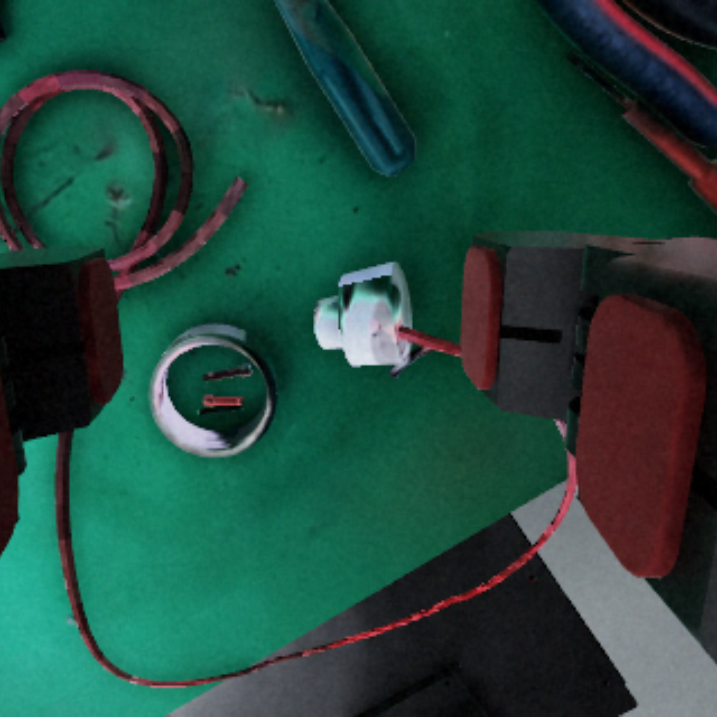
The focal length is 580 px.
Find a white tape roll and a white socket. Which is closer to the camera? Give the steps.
White tape roll: at (249, 433), depth ≈ 23.6 cm
White socket: at (343, 319), depth ≈ 20.0 cm
Depths: 20.0 < 23.6
Closer to the camera: white socket
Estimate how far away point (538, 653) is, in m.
0.744
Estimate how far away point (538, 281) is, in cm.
12.4
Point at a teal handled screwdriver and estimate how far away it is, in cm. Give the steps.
Position in the image: (339, 63)
Edge pixels: (325, 94), (371, 65)
Apparent size = sqrt((371 - 325)^2 + (94 - 65)^2) = 54 px
True size ≈ 1.8 cm
Distance from the camera = focal length * true size / apparent size = 580 * 1.8 / 54 = 19.3 cm
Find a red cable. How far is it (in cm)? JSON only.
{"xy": [50, 84], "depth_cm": 20.2}
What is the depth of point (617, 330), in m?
0.077
